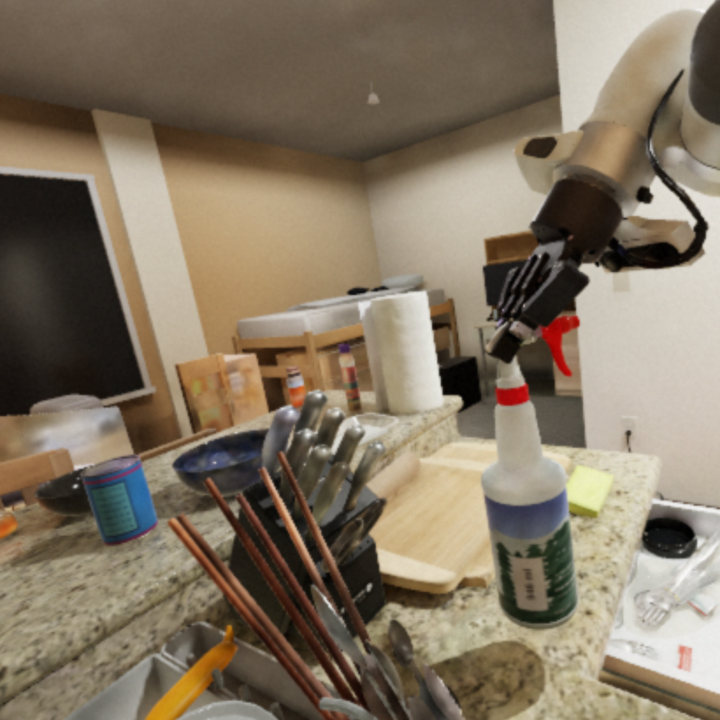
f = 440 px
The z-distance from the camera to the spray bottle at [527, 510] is 39.0 centimetres.
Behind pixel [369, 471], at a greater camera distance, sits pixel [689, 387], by 113.3 centimetres.
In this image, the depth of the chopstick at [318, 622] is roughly 33.0 centimetres.
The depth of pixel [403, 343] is 101.1 centimetres.
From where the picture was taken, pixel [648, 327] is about 170.7 centimetres away.
